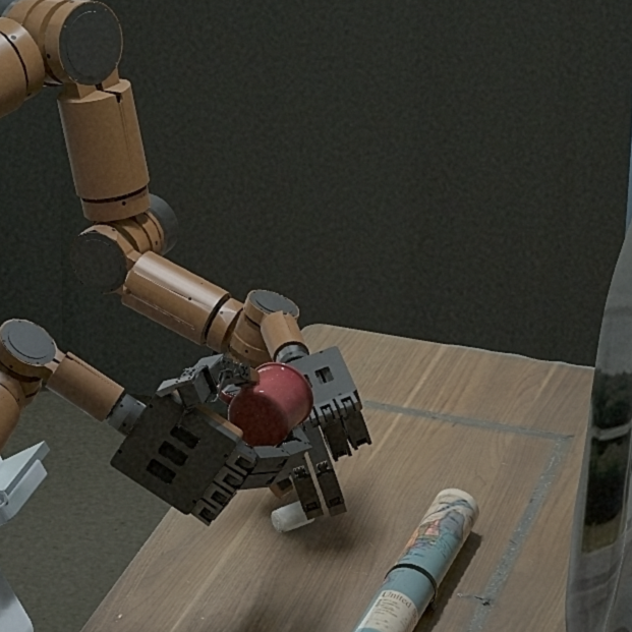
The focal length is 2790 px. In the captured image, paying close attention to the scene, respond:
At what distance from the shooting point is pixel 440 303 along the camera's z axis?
5483mm

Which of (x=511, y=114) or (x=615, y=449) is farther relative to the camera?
(x=511, y=114)

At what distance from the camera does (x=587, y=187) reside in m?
5.268

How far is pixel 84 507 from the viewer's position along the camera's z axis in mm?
5477

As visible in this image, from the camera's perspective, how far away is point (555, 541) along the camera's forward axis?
3731mm

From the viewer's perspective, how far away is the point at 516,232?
17.590 ft

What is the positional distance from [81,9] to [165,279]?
1.299 ft

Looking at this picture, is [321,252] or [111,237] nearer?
[111,237]

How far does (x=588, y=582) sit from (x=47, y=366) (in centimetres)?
92.0

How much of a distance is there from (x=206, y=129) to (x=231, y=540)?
188.2 centimetres

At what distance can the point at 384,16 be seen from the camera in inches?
206.63

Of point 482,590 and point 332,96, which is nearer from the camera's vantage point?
point 482,590

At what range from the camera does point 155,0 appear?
17.736 ft

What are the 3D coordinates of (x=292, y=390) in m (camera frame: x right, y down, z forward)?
(-0.029, 0.093, 3.511)

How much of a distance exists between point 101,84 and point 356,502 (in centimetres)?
70.2

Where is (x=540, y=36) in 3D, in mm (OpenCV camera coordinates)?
(416, -518, 5168)

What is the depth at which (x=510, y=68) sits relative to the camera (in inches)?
205.33

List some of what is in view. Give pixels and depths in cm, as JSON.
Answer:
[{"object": "rolled map", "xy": [418, 567], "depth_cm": 355.4}]
